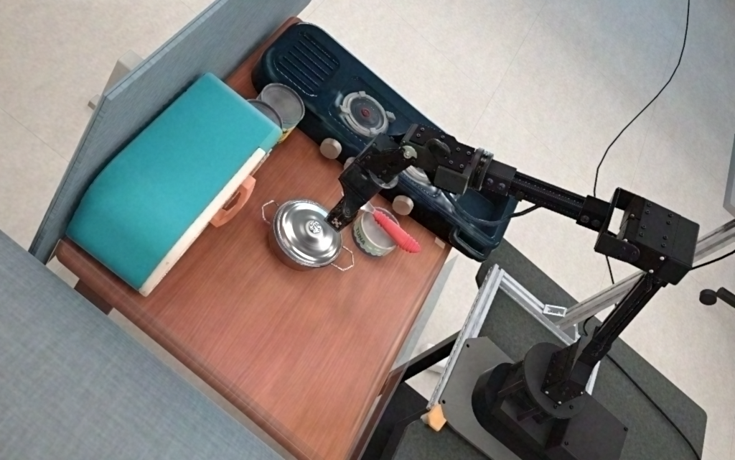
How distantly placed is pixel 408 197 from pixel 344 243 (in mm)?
127

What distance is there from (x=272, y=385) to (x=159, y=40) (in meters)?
1.299

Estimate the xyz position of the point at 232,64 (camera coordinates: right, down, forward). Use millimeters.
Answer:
(-190, -232, 1119)

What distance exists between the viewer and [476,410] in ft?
3.602

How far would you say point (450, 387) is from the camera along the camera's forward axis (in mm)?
1102

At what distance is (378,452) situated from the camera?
1.565 m

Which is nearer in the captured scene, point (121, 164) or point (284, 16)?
point (121, 164)

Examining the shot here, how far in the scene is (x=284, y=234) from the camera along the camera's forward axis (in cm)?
99.9

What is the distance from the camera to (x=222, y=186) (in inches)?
33.11

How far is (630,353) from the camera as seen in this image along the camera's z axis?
1.371 m

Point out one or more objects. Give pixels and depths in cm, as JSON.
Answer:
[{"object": "silver lid", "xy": [311, 236], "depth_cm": 101.1}, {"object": "fork", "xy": [413, 246], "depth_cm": 109.8}, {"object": "teal toy microwave", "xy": [121, 228], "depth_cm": 80.1}, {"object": "silver pot", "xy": [273, 234], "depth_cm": 101.3}]

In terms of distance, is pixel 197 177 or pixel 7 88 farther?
pixel 7 88

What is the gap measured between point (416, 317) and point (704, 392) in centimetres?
173.7

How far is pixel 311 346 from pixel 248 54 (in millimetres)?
472

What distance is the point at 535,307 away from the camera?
50.13 inches

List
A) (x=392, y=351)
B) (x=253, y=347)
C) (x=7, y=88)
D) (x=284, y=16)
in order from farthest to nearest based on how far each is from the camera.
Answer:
(x=7, y=88) > (x=284, y=16) > (x=392, y=351) > (x=253, y=347)

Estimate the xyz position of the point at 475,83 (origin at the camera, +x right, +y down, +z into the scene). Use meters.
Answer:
(0.352, -0.475, 2.599)

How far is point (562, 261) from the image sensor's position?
2.416 meters
